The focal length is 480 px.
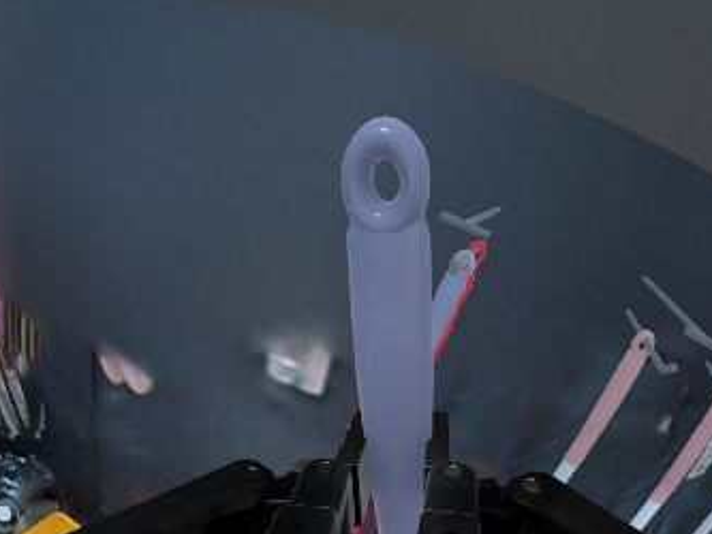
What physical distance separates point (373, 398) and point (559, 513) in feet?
0.187

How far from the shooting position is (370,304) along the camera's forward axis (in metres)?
0.116

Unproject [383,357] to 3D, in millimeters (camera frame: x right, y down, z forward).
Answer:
(7, 23, 119)

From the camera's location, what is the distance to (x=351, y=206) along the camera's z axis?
11.0cm

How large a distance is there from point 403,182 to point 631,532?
8.9 cm

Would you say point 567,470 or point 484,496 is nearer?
point 484,496

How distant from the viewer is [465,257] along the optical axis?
400 mm

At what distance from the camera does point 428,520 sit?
8.1 centimetres

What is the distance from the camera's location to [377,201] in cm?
11.2

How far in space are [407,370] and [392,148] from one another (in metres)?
0.055

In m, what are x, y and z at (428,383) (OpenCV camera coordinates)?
(0.019, 0.031, 0.123)

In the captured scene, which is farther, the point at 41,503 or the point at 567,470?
the point at 41,503

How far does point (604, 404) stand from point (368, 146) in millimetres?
398

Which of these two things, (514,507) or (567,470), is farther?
(567,470)

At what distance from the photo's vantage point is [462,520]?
81 millimetres

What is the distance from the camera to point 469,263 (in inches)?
15.76

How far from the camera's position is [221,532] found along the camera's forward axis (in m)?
0.106
